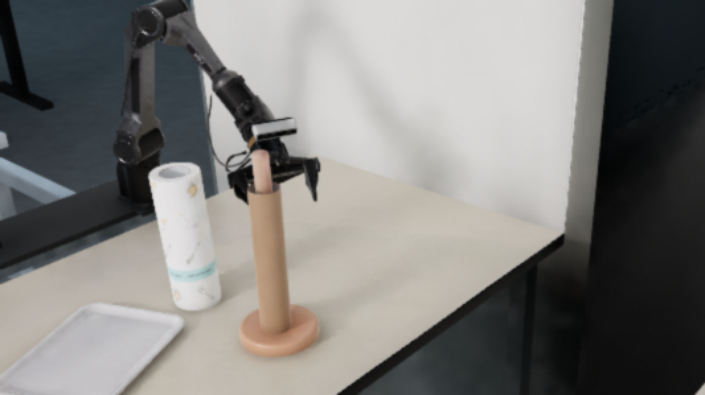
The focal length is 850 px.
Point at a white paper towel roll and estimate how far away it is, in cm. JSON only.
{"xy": [184, 251], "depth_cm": 140.3}
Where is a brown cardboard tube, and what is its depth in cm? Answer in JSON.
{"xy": [270, 218], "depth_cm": 126.5}
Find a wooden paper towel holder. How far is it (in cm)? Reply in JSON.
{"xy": [266, 346], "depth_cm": 133.2}
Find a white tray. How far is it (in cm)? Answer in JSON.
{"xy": [93, 333], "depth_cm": 139.6}
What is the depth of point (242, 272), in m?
1.579
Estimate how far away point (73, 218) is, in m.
1.719
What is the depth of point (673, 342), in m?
2.683
